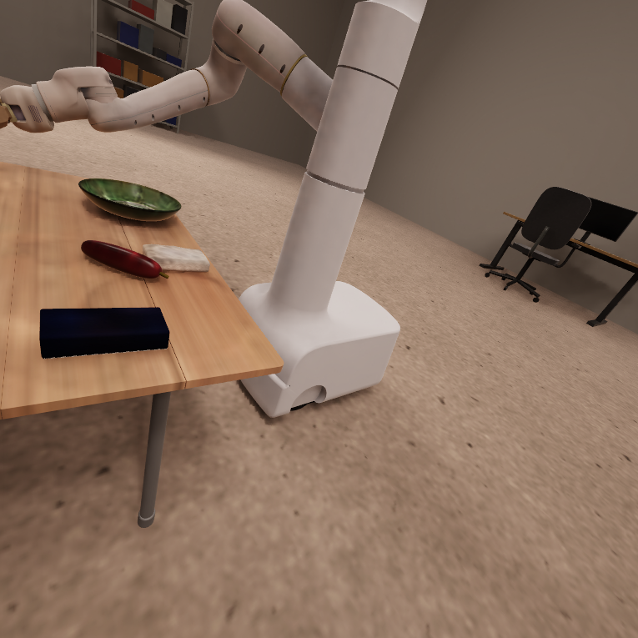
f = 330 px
Range to the white sponge seen at (x=199, y=262) in centimeters? Leave out the unit.
62.0
Which one's further back, the green plate seen at (x=163, y=208) or the surface at (x=23, y=615)?
green plate seen at (x=163, y=208)
Would you say the surface at (x=99, y=416) or the dark blue eraser seen at (x=110, y=322) is farther from the camera?
surface at (x=99, y=416)
